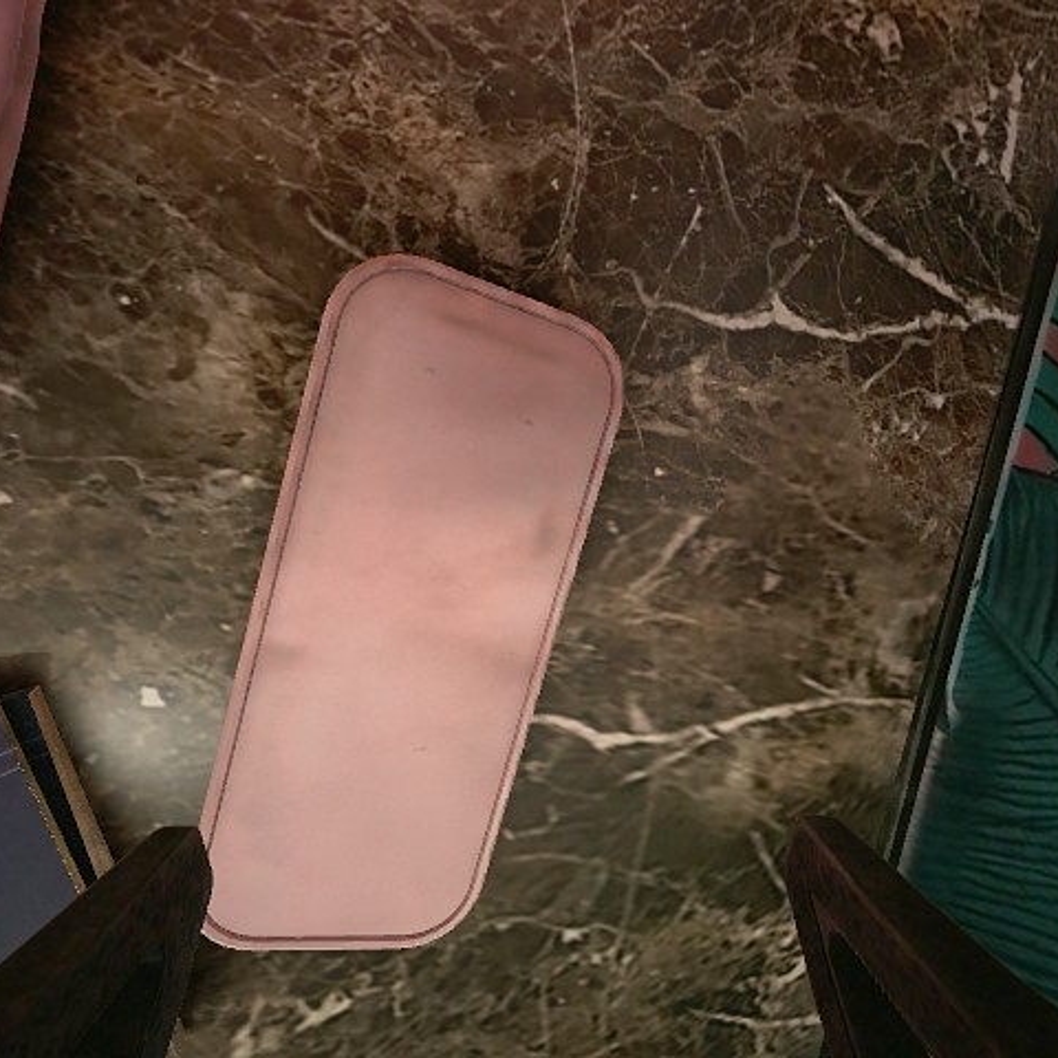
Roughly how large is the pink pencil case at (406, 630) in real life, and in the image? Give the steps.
Real span ~ 20.3 cm
Edges: (329, 949), (491, 284)
Span in the image = sqrt((491 - 329)**2 + (949 - 284)**2) = 684 px
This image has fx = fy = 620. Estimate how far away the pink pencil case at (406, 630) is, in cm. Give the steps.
Distance from the camera = focal length * real span / span in the image = 620 * 20.3 / 684 = 18.4 cm
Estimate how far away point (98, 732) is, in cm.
18.3
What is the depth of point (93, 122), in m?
0.157
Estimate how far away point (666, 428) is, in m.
0.224
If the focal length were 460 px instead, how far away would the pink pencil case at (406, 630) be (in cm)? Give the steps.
Distance from the camera = focal length * real span / span in the image = 460 * 20.3 / 684 = 13.7 cm
